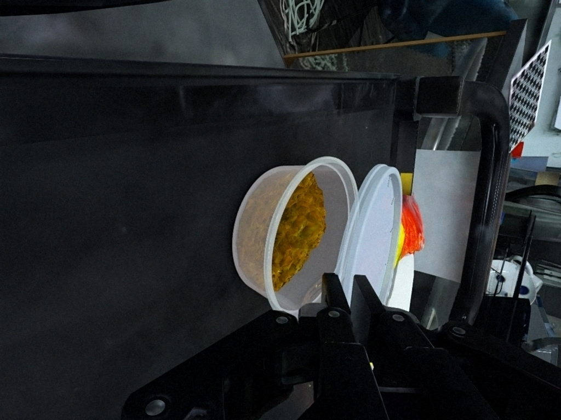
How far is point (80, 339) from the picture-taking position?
0.157 meters

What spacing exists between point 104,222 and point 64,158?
0.033 metres

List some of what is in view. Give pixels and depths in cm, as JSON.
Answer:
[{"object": "chequered board", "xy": [521, 120], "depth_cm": 104.7}, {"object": "black dish rack", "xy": [514, 303], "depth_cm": 77.5}]

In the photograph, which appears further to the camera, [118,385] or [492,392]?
[118,385]

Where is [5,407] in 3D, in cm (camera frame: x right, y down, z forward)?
(-11.3, 8.1, 13.8)

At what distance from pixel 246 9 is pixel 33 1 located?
136.4cm

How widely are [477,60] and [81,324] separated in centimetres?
107.1

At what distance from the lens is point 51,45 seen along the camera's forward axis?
2.638 ft

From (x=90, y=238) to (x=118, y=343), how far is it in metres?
0.060

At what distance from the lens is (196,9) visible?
3.573 feet

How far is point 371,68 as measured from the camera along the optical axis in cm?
107.9

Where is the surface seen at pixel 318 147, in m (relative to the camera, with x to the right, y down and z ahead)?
(0.032, -0.054, 0.288)

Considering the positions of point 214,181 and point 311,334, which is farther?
point 214,181

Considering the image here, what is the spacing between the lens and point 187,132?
0.598 ft

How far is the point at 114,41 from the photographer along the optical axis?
91.3cm

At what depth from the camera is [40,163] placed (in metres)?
0.132

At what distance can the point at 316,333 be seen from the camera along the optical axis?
11.2cm

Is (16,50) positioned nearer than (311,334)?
No
